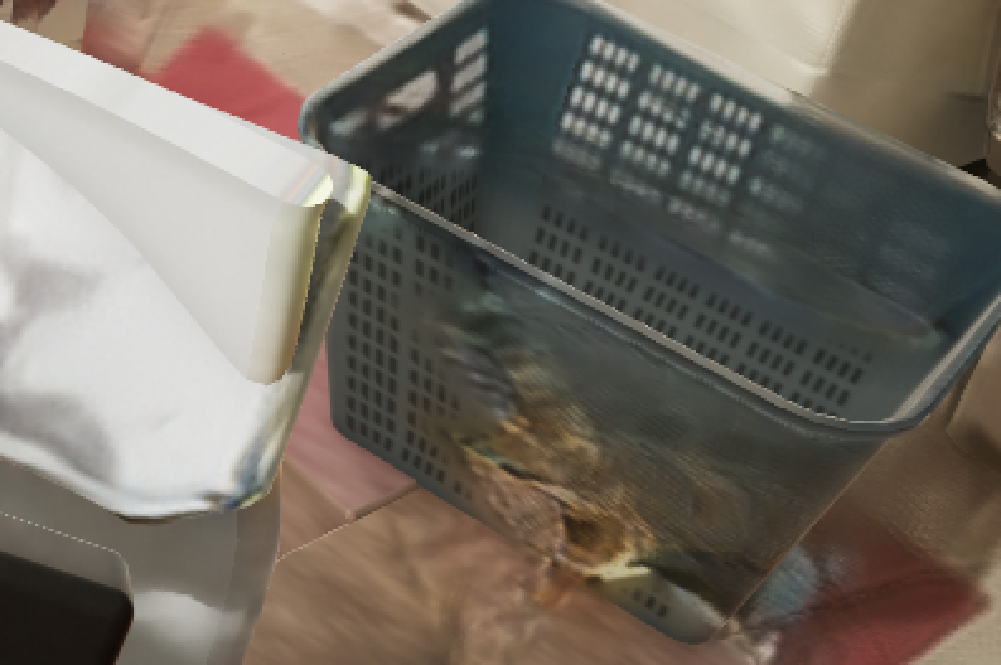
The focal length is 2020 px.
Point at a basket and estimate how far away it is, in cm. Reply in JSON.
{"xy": [601, 180], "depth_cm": 190.5}
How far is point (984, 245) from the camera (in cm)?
171.0
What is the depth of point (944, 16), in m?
2.031
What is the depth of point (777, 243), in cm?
182.2
